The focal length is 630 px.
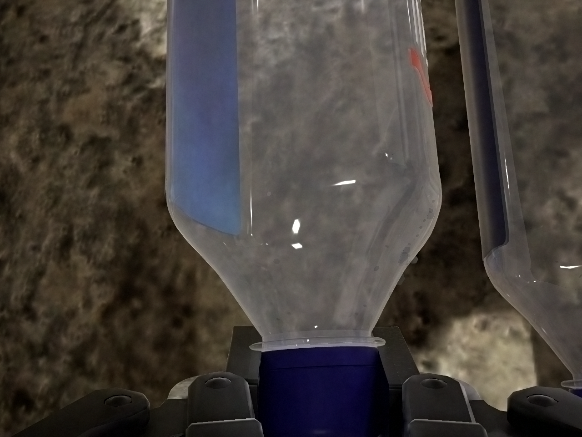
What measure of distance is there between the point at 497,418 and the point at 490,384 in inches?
3.54

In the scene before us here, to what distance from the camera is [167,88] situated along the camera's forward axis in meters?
0.154

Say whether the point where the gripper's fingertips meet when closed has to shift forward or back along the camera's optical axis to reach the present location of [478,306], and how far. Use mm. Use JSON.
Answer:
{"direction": "forward", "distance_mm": 45}

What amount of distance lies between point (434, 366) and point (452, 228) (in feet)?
0.155

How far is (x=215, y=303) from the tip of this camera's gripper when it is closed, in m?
0.078

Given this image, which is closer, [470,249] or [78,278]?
[470,249]

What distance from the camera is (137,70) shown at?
270mm

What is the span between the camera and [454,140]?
22.8 centimetres

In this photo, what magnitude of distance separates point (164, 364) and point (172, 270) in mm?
35

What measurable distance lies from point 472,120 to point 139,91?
0.145 metres

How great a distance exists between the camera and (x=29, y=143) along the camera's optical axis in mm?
276

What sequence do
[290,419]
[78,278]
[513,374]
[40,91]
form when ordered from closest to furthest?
[290,419] < [513,374] < [78,278] < [40,91]

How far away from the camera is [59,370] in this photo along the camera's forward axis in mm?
248

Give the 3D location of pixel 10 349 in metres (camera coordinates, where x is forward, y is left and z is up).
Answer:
(0.256, 0.113, -0.053)

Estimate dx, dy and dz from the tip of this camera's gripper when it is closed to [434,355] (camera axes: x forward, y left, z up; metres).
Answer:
(0.045, -0.042, -0.008)

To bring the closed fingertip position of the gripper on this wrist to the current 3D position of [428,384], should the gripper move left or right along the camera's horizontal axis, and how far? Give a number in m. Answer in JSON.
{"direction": "right", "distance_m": 0.019}

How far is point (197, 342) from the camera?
0.773ft

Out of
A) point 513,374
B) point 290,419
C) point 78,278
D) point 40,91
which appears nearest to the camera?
point 290,419

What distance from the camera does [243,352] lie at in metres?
0.146

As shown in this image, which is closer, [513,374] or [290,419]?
[290,419]

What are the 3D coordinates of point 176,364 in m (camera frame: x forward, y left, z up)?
(0.236, 0.043, -0.054)

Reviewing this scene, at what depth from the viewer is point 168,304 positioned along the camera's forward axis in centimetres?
24.2

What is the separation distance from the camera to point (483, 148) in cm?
17.4

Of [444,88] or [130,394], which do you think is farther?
[444,88]

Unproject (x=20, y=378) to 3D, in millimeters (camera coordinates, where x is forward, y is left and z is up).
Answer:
(251, 107, -63)

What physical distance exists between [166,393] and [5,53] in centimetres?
17.4

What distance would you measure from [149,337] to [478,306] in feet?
0.396
